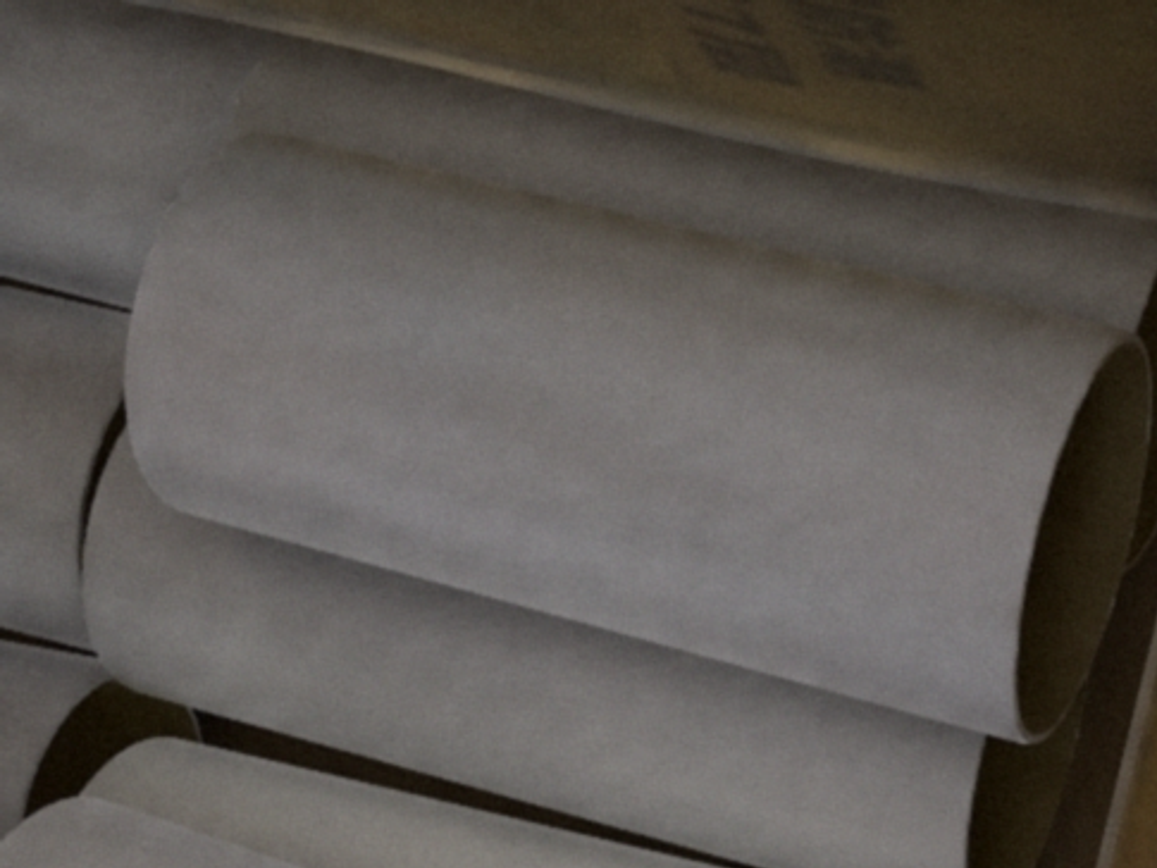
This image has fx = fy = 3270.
How long would the white paper tube located at (571,358) be if I held it up to a ruler? (Unit: inches)
Answer:
4.3
how wide would u say the white paper tube located at (571,358) is
(Unit: inches)
Answer:
1.7
Distance of the white paper tube located at (571,358) from the lens? (Unit: inches)
Answer:
12.9
